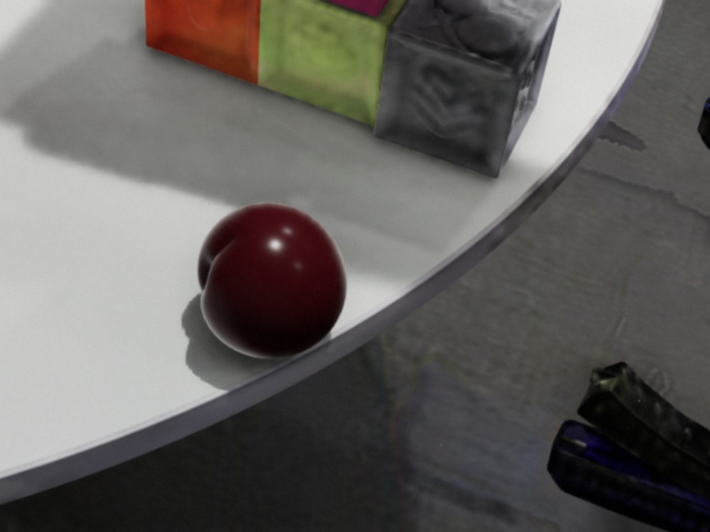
camera-nearest of the grey cube located at (469, 75) and the point at (267, 462) ... the grey cube located at (469, 75)
nearest pick (the point at (388, 454), the dark red ball located at (257, 284)) ... the dark red ball located at (257, 284)
3D distance between the grey cube located at (469, 75) and the dark red ball located at (257, 284) ... 13.9 centimeters
the point at (215, 235) camera depth ... 52.1 centimeters
the point at (653, 66) vs the point at (658, 465) depth delta ... 132.5 centimeters
distance from camera to the point at (110, 303) ... 55.0 centimeters
point-to-point distance the point at (96, 441)–the point at (267, 462) ... 91.5 centimeters
